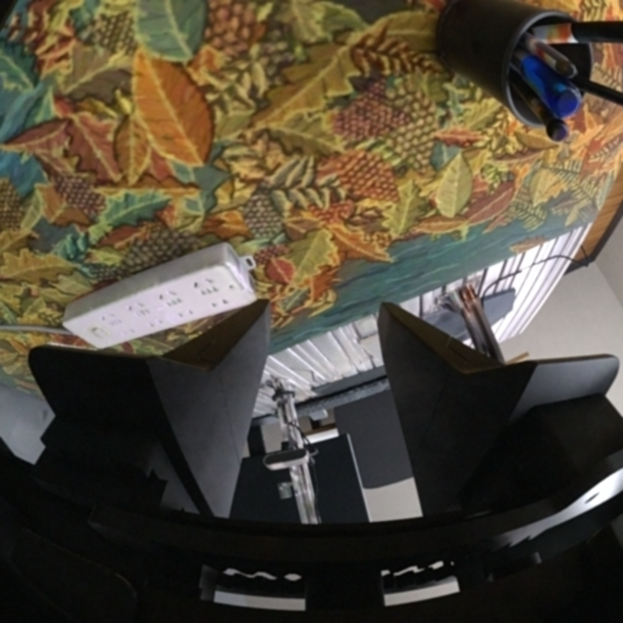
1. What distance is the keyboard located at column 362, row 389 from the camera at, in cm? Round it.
81
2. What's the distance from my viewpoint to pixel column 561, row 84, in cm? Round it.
7
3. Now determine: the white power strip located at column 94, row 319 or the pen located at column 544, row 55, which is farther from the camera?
white power strip
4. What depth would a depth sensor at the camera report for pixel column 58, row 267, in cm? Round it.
24
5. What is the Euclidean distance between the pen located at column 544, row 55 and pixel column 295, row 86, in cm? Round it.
15
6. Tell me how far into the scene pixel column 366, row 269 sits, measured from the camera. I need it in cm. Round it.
37
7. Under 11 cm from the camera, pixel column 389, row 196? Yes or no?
no
